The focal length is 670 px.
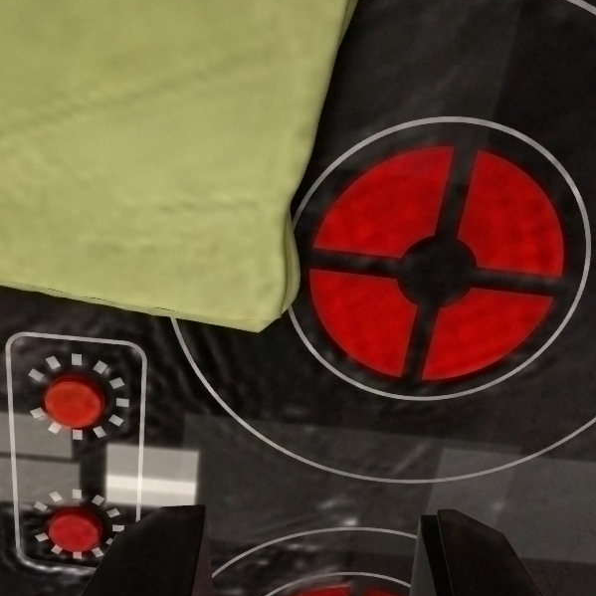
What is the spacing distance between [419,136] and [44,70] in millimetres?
65

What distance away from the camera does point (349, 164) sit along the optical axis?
0.404 ft

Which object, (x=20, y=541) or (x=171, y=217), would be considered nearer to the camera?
(x=171, y=217)

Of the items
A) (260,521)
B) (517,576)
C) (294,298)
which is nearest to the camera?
(517,576)

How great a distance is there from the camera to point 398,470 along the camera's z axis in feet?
0.506

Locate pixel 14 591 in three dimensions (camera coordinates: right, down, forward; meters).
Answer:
(-0.072, 0.074, 0.169)

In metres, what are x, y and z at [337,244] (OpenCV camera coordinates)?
(0.008, -0.010, 0.130)

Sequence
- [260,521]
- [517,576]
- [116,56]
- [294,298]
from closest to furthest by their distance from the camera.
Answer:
[517,576], [116,56], [294,298], [260,521]

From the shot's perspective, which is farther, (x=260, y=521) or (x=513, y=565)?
(x=260, y=521)

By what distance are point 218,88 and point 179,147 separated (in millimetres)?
12

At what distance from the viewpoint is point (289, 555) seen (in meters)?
0.165

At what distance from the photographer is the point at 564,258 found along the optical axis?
0.132 meters

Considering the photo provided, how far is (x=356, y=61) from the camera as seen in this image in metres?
0.115

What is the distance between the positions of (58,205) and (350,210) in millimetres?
53

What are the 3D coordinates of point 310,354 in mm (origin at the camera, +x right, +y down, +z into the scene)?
(3, 12, 140)

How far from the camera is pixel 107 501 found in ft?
0.514

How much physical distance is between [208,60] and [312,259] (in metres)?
0.042

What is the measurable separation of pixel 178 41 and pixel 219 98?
0.035 ft

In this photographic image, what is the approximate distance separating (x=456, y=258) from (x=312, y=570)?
3.50 inches

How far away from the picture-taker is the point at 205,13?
10.5 centimetres

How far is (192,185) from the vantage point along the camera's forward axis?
0.384 feet

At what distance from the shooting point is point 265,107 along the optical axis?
0.111 meters
